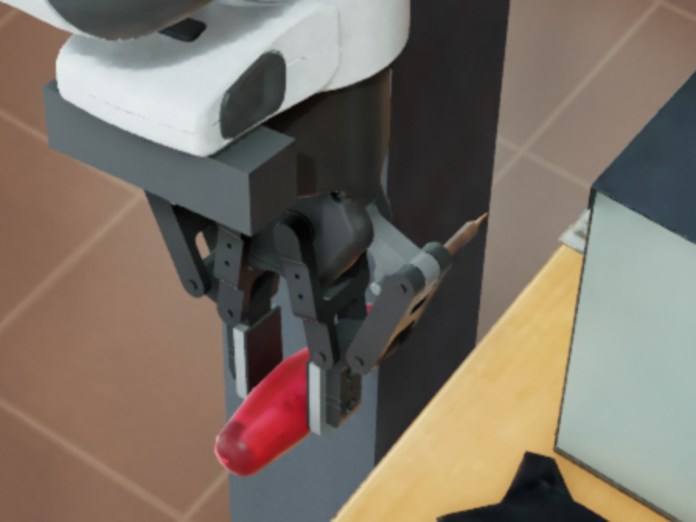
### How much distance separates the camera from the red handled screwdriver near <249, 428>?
82.9 centimetres

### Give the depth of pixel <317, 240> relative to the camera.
78.2 centimetres

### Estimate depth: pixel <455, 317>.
158.8 centimetres

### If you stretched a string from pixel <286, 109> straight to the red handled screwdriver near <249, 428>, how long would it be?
15.5 centimetres

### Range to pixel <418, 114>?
134.2 centimetres

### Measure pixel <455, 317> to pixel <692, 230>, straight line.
76.8 centimetres

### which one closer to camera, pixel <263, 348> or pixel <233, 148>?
pixel <233, 148>

